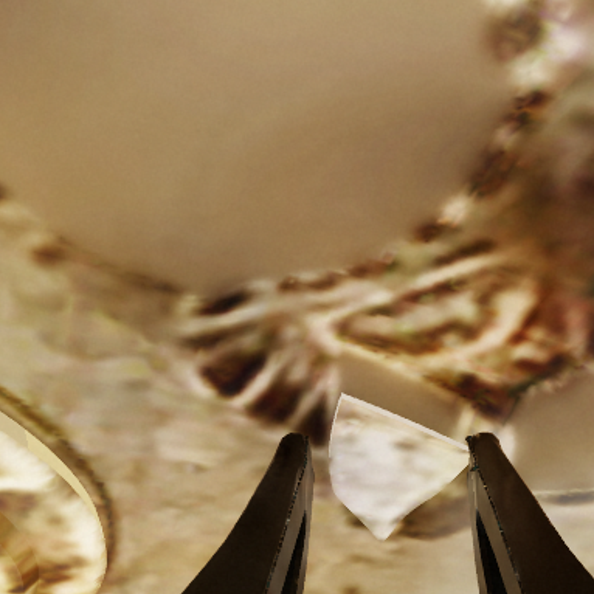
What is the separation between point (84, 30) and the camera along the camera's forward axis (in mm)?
73

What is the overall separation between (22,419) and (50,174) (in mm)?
64

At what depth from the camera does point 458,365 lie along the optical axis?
13.0cm

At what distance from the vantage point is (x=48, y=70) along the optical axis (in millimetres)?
78

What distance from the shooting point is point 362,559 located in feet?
0.568

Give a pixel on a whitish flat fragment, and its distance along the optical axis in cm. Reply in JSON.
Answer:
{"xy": [380, 467], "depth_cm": 13.6}

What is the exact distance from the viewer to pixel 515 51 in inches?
2.71

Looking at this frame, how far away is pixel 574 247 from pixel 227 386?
72mm

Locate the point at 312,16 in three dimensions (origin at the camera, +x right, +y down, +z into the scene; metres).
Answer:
(0.002, -0.034, 0.068)

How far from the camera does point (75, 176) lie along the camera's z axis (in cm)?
9.0

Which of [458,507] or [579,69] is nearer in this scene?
[579,69]

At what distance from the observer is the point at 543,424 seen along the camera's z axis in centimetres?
13.4

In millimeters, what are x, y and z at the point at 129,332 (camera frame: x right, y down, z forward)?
(-29, 5, 116)

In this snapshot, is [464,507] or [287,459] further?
[464,507]

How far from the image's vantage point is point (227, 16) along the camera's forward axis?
0.228 ft

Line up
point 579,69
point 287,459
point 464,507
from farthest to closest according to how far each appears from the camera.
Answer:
1. point 464,507
2. point 287,459
3. point 579,69

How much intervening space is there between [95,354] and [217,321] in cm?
2.3

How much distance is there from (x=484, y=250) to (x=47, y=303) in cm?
7.6
